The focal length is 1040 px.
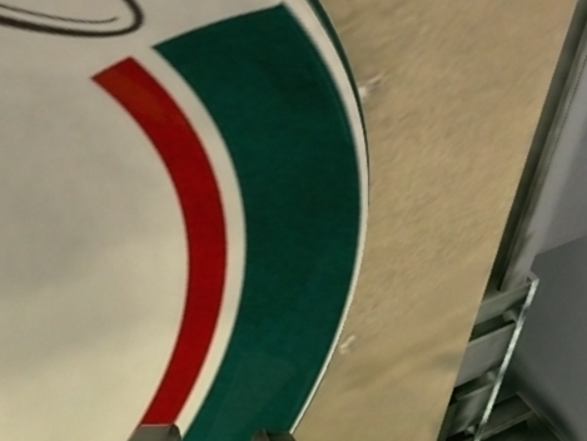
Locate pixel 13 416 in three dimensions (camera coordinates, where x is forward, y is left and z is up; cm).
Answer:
(17.8, 4.8, -3.4)

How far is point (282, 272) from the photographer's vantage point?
0.585 ft

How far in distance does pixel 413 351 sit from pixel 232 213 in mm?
128

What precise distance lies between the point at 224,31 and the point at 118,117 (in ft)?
0.075

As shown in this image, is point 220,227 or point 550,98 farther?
point 550,98

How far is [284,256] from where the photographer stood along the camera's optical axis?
17.6 centimetres

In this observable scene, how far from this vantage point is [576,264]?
0.361 meters

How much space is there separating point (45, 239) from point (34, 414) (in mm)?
41

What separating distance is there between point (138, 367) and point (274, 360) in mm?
25

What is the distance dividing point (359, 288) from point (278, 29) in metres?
0.125

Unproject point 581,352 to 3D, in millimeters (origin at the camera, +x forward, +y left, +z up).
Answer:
(372, -101, -47)

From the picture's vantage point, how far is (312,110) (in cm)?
14.8

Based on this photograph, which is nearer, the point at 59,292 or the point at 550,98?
the point at 59,292

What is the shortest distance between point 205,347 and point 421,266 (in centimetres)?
8.4

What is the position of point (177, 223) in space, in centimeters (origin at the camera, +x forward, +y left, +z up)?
(16.7, 1.9, -0.1)

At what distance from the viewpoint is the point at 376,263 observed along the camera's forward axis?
0.807ft

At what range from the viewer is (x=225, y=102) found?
0.147 meters

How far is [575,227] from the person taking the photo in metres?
0.335

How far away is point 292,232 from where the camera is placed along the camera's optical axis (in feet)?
0.562

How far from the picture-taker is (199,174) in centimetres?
16.0
